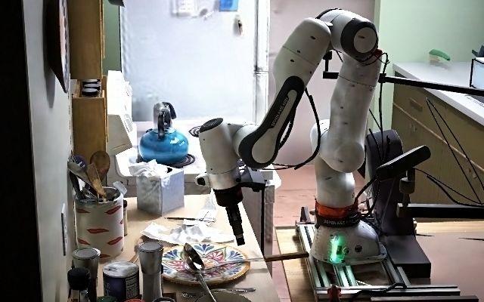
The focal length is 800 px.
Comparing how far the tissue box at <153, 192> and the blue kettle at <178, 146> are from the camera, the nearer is the tissue box.
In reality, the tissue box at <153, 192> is 0.16 m wide.
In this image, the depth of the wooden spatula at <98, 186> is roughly 2.21 m.
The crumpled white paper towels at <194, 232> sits 2.45 m from the camera.
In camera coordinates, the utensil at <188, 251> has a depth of 2.22 m.
